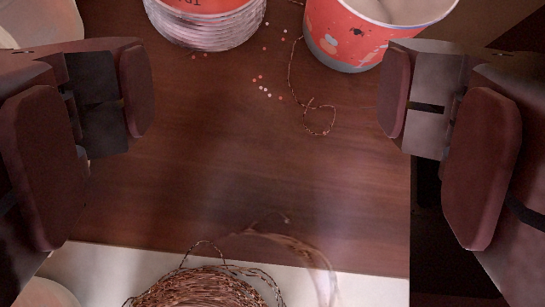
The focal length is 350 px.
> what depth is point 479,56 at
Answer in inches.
3.4 inches.
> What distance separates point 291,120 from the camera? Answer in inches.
17.9 inches.
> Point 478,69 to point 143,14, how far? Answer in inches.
18.5 inches.
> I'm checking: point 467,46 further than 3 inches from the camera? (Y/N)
Y.
